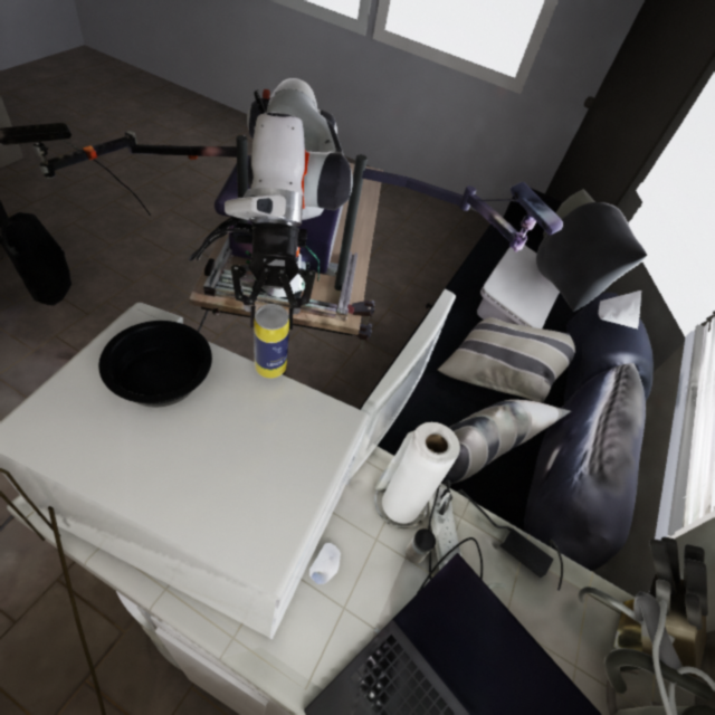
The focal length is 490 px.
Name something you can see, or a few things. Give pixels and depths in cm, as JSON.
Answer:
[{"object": "paper towel roll", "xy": [416, 465], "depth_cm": 93.5}, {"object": "black bowl", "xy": [142, 354], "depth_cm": 91.2}, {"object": "gray pillow", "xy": [581, 272], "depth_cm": 192.8}]

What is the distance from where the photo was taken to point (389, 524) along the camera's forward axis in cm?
111.2

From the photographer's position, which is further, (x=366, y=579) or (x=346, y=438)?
(x=366, y=579)

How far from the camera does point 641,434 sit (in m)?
1.559

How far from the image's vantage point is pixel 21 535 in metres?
1.827

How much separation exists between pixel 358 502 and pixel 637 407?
1.022 m

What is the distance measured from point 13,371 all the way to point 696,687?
2.600 m

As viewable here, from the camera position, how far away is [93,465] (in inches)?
30.26

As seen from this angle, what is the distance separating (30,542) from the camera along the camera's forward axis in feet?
5.963

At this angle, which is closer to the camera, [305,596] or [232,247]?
[305,596]

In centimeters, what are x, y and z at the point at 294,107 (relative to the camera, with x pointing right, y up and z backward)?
(-12.8, 50.5, -100.1)

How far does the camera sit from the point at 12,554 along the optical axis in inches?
70.19

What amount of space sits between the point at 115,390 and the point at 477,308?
1.871m

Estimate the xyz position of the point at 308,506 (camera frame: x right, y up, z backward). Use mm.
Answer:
(-77, -237, -785)

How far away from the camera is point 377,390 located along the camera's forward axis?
952 millimetres

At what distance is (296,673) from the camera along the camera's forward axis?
0.903 meters

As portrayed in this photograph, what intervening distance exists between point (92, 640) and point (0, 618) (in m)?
0.315

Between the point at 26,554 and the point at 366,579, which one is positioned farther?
the point at 26,554
